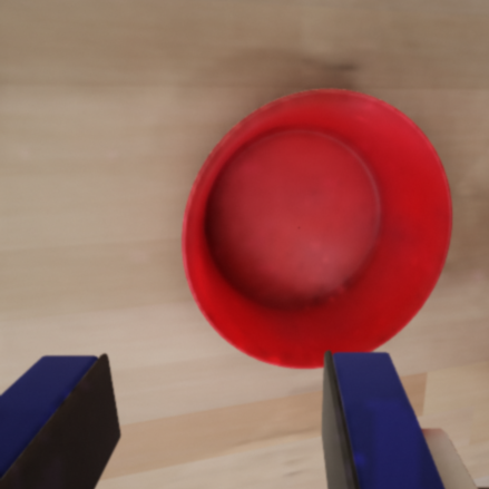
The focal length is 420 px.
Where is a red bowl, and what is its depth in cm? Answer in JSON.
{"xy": [280, 203], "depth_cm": 21.1}
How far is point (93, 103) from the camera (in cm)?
17.9
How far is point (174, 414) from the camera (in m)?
0.235
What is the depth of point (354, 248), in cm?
23.0
